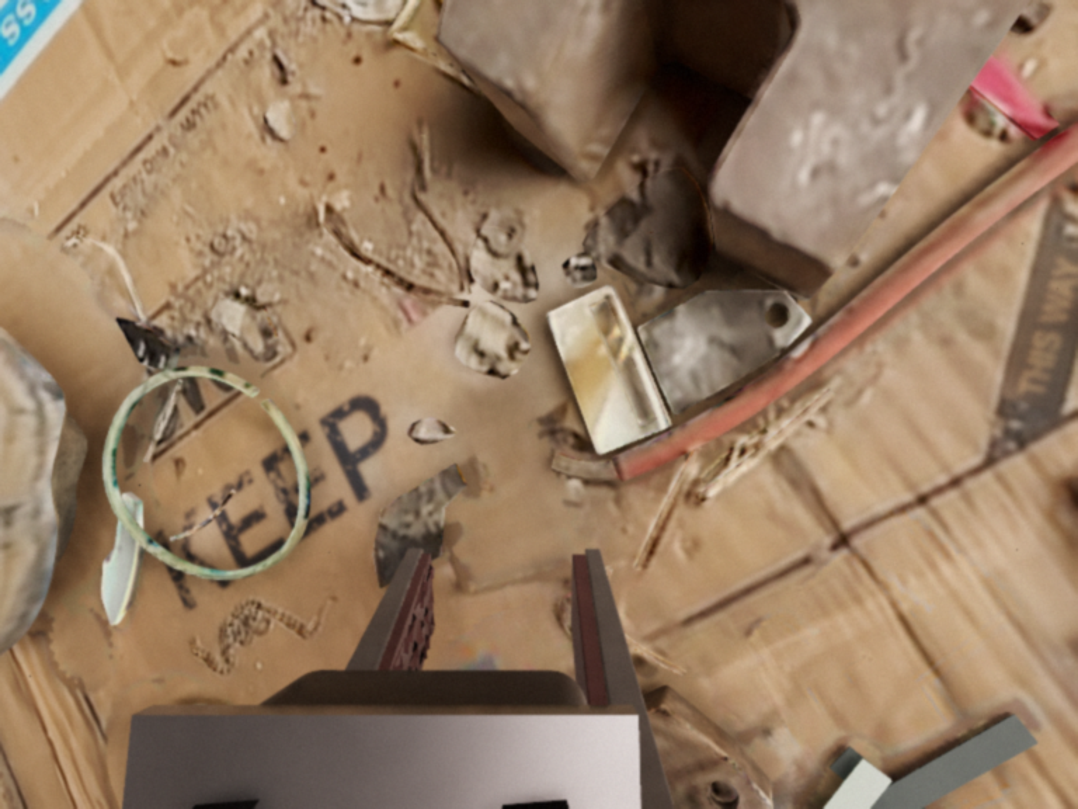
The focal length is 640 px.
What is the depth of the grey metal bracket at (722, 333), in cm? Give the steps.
Real span: about 4.0 cm
Edges: (654, 372), (790, 295)
Apparent span = sqrt((790 - 654)^2 + (372 - 295)^2) = 156 px
Depth = focal length * real span / apparent span = 640 * 4.0 / 156 = 16.4 cm
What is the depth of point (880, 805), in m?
0.168
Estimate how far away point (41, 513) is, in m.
0.205
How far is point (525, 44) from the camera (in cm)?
13.5
